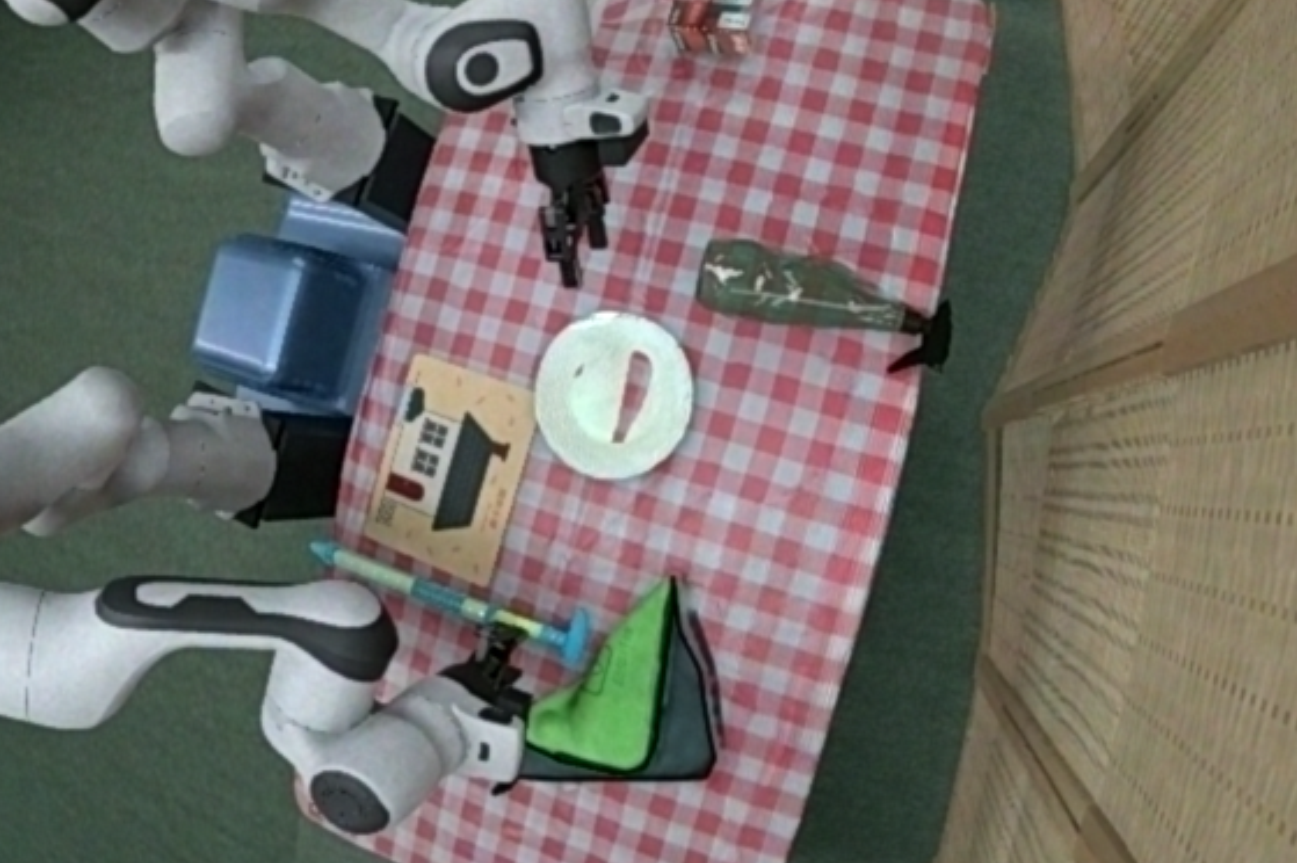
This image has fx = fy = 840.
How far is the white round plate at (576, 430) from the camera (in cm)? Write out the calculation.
Physical size ≈ 20.3 cm
Opposite edges: (555, 452), (671, 336)
Apparent size = √((671 - 555)² + (452 - 336)²) = 164 px
Distance from the camera = focal length · physical size / apparent size = 840 · 20.3 / 164 = 104.0 cm
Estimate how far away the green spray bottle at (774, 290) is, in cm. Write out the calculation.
Physical size ≈ 22.8 cm
Opposite edges: (701, 264), (885, 331)
Apparent size = √((885 - 701)² + (331 - 264)²) = 196 px
Distance from the camera = focal length · physical size / apparent size = 840 · 22.8 / 196 = 97.7 cm
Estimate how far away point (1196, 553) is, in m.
0.63
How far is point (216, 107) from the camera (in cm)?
76.0
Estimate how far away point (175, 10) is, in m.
0.67
